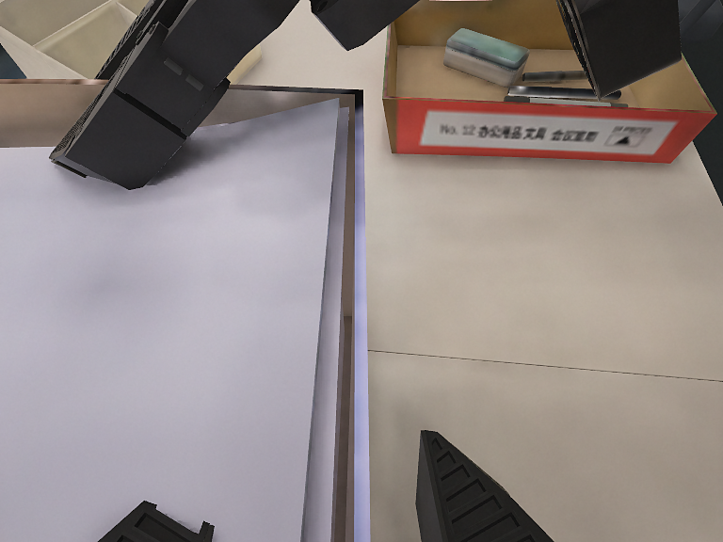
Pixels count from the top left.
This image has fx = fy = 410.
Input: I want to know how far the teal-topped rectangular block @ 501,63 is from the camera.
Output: 505 mm
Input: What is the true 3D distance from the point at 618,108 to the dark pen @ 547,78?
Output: 150 mm
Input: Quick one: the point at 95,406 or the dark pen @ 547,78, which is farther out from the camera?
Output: the dark pen @ 547,78
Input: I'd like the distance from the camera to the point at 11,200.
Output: 159 mm
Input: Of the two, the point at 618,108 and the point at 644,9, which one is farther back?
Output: the point at 618,108
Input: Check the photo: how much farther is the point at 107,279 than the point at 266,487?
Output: 42 mm
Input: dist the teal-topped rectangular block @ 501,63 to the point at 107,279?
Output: 526 mm
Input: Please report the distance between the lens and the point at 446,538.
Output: 80 mm
